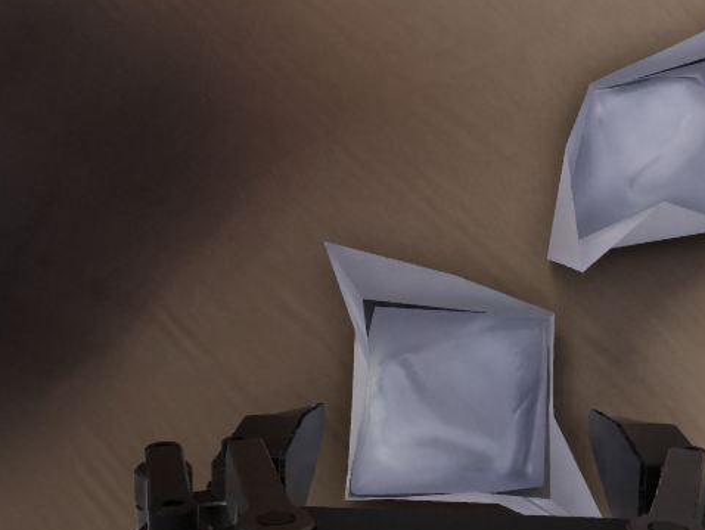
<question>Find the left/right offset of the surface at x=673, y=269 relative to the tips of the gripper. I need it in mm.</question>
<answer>60 mm to the right</answer>
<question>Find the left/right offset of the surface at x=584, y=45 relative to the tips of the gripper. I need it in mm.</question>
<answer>37 mm to the right</answer>
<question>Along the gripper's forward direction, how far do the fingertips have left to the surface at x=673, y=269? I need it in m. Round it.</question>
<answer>around 0.03 m</answer>
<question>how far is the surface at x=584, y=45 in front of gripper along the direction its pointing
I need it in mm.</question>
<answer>around 42 mm</answer>
